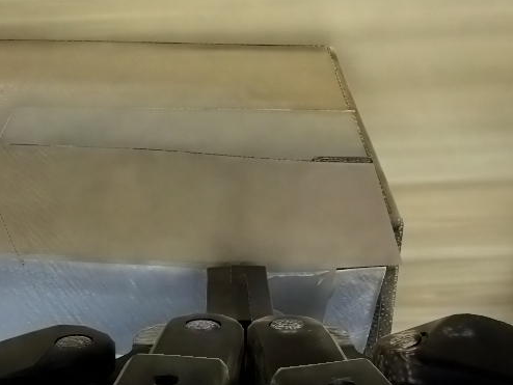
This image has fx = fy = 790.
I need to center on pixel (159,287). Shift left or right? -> Left, as far as I can tell.
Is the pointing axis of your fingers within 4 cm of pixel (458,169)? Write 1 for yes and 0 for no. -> 0
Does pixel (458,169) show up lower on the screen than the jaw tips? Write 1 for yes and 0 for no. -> 0.
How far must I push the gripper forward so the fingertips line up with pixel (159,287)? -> Around 0.7 cm to go.
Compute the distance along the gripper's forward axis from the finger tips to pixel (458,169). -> 13.0 cm in the pointing direction.
